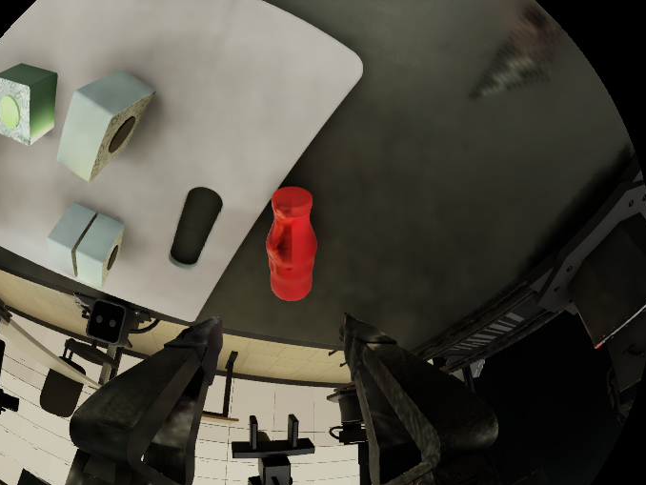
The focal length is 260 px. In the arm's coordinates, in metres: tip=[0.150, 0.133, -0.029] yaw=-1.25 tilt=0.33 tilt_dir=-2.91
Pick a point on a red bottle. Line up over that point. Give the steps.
Red bottle: pixel (281, 245)
Where the gripper would land: (283, 258)
Gap right in the picture: about -0.001 m
Gap up in the picture: about 0.008 m
Picture right, in the arm's axes = (cos(yaw), sin(yaw)) = (cos(-1.25), sin(-1.25)) = (0.315, -0.949)
Picture up, in the arm's axes = (-sin(yaw), cos(yaw)) = (0.949, 0.315)
Move = gap right * picture right + gap up * picture up = -0.001 * (0.315, -0.949) + 0.008 * (0.949, 0.315) = (0.007, 0.003) m
New position = tip + move = (0.150, 0.133) + (0.007, 0.003) = (0.157, 0.136) m
Length of the move = sqrt(0.007^2 + 0.003^2) = 0.008 m
Already lined up (within 0.02 m)? 0.008 < 0.02, so yes
